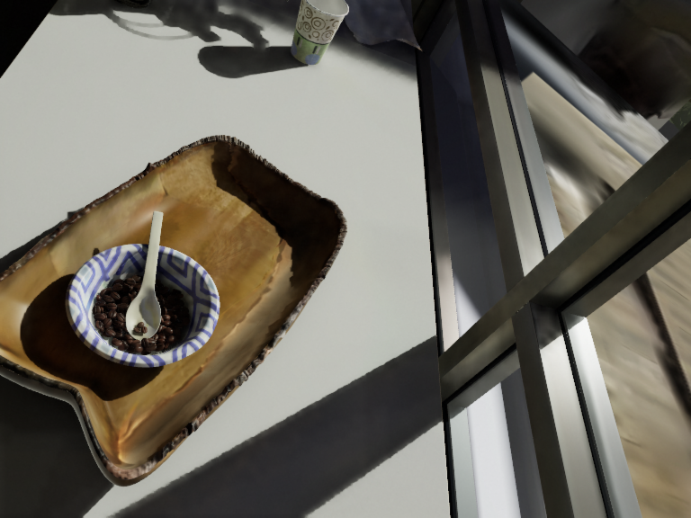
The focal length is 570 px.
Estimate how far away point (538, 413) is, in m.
0.742
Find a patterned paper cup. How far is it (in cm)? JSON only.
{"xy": [311, 49], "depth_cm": 104.3}
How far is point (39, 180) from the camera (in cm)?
70.1
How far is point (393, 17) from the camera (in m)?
1.316
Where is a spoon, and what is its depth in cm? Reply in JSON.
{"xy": [147, 299], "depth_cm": 62.2}
